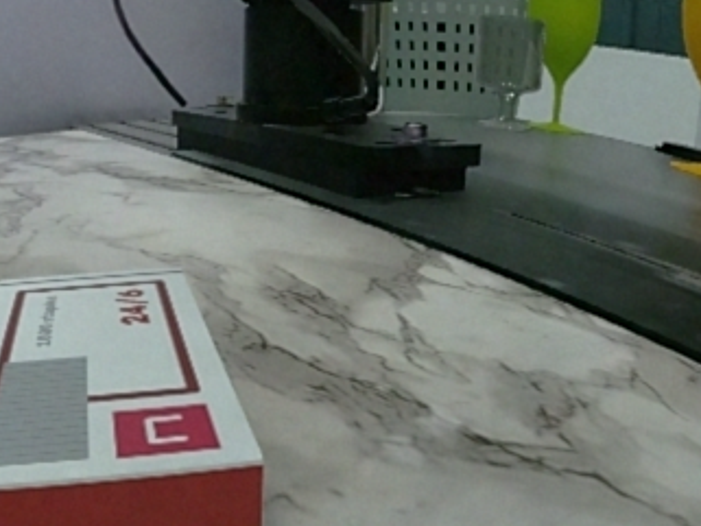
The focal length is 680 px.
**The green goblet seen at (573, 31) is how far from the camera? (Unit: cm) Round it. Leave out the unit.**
67

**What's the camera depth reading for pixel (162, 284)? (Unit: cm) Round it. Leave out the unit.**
12

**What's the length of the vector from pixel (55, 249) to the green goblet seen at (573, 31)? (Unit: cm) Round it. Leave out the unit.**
64

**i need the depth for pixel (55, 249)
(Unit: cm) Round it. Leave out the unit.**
19

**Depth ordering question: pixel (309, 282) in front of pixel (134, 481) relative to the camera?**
no

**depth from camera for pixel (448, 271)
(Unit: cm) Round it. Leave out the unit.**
19

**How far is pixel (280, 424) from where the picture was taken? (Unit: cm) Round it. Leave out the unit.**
10

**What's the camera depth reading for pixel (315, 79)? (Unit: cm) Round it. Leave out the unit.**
32

